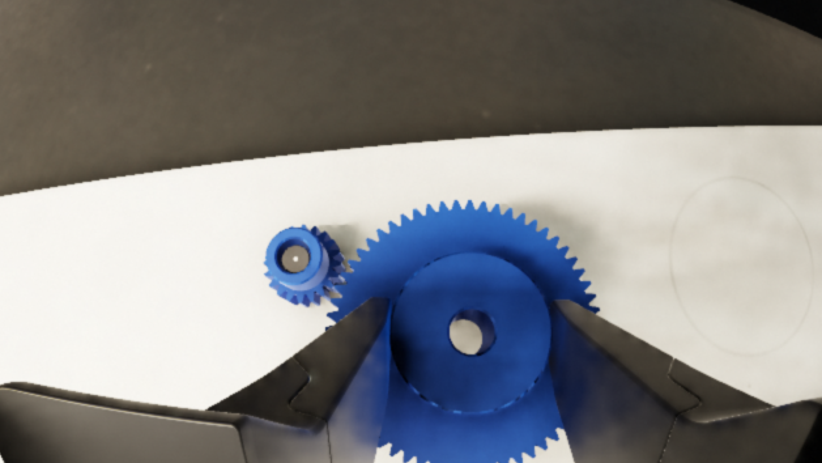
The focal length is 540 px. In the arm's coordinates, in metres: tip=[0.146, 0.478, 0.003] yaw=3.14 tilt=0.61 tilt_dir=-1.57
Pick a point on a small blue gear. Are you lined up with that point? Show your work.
Small blue gear: at (326, 250)
Spot straight below the gripper: (452, 335)
Gap right in the image ≈ -0.036 m
Gap up in the image ≈ 0.022 m
Image right, in the arm's axes = (cos(yaw), sin(yaw)) = (cos(3.14), sin(3.14)) = (-1.000, 0.002)
Image up, in the arm's axes = (-sin(yaw), cos(yaw)) = (-0.002, -1.000)
Move = gap right × image right + gap up × image up = -0.036 × (-1.000, 0.002) + 0.022 × (-0.002, -1.000) = (0.036, -0.022) m
Goal = tip + move = (0.146, 0.478) + (0.036, -0.022) = (0.182, 0.456) m
Distance to move = √(0.036² + (-0.022)²) = 0.042 m
Lined up (within 0.02 m)? 0.042 ≥ 0.02, so no
